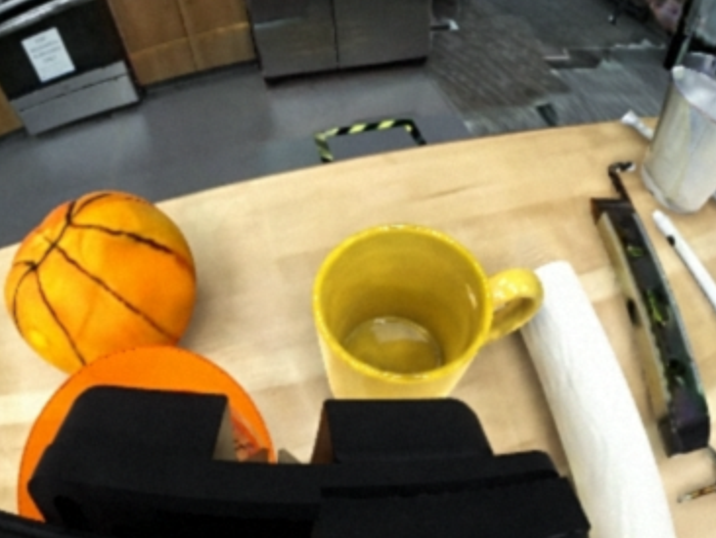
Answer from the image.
(1) distance camera the small black spirit level at (683, 398)
Round it. Don't use digits.
Solution: twenty-five centimetres
(2) distance camera the whitish grey cup at (697, 132)
Round it. Don't use digits.
Solution: thirty centimetres
(3) distance camera the yellow mug at (400, 317)
Round it. Don't use digits.
Solution: thirty centimetres
(4) distance camera the orange pumpkin at (130, 253)
Round it. Don't use digits.
Solution: twenty-three centimetres
